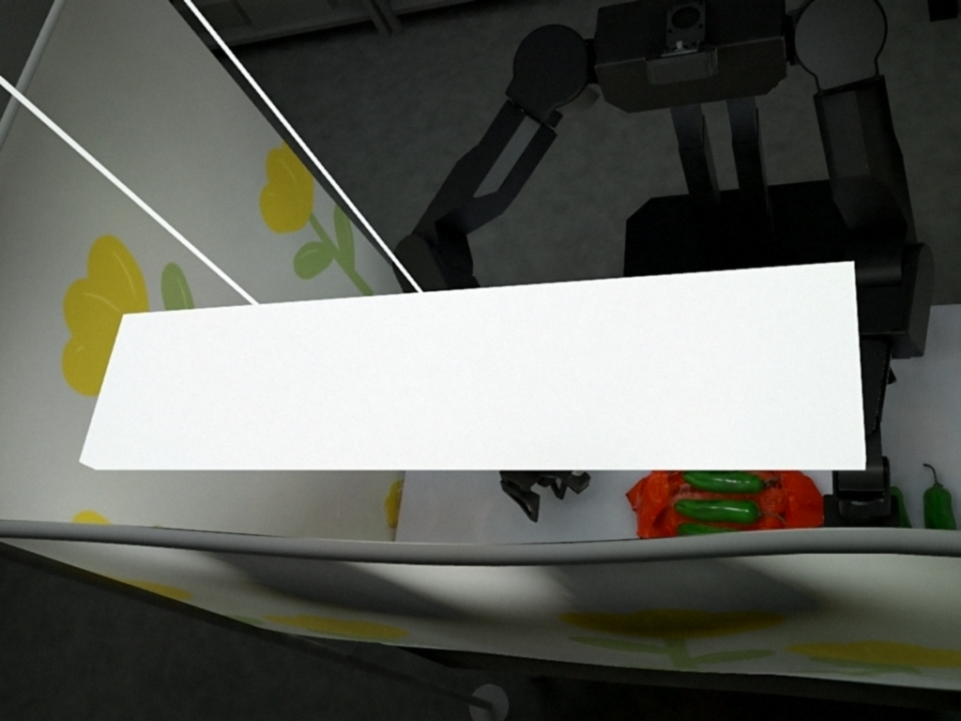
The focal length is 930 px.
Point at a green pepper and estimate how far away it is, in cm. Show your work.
Pixel: (725, 512)
Edges: (675, 510), (771, 512)
Span in pixels = √((771 - 675)² + (512 - 510)²) = 96 px
Physical span ≈ 14.9 cm
Distance = focal length × physical span / span in pixels = 930 × 14.9 / 96 = 144.3 cm
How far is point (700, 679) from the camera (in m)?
1.563
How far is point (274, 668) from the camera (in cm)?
247.4
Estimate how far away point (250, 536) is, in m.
0.663
